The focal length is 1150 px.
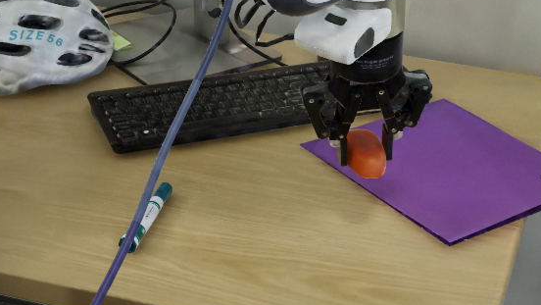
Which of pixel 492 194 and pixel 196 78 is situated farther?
pixel 492 194

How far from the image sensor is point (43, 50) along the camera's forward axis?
1.553 metres

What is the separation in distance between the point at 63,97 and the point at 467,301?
2.200 feet

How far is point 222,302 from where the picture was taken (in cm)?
115.4

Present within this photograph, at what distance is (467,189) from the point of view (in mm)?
1345

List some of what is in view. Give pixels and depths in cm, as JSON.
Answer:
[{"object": "black cable", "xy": [131, 11], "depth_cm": 178.3}, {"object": "white bike helmet", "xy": [22, 38], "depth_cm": 154.0}]

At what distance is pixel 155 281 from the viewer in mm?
1185

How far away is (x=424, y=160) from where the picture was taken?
4.635 ft

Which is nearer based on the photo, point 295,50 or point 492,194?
point 492,194

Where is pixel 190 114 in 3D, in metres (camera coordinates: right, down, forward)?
(-0.102, -0.049, 1.488)

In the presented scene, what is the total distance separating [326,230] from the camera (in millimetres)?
1277

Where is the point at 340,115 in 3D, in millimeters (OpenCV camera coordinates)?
(74, -39, 1206)

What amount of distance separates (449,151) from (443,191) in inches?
4.15

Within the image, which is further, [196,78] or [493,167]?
[493,167]

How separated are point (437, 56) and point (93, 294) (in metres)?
0.820

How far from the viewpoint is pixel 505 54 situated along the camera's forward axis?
5.757ft

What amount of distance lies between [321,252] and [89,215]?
266mm

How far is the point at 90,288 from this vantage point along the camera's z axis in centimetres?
117.3
